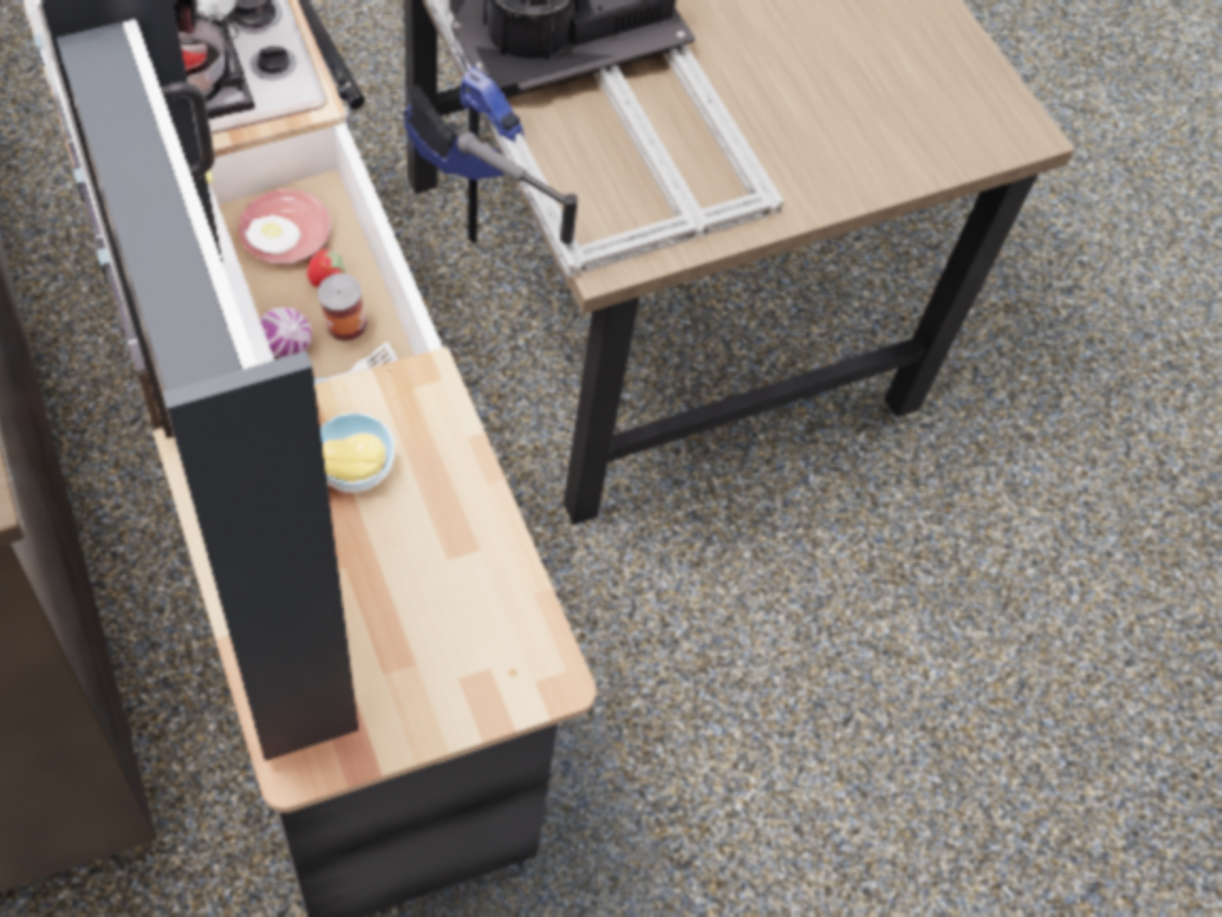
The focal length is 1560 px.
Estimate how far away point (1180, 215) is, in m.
2.239
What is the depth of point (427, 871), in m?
1.677
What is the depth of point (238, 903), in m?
1.749
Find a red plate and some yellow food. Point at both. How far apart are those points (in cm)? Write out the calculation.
Red plate: pixel (306, 204), depth ≈ 169.0 cm
Yellow food: pixel (372, 455), depth ≈ 138.2 cm
Offset across the image ≈ 28.3 cm
Depth offset = 169.0 − 138.2 = 30.8 cm
Straight-line distance = √(offset across the image² + depth offset²) = √(28.3² + 30.8²) = 41.8 cm
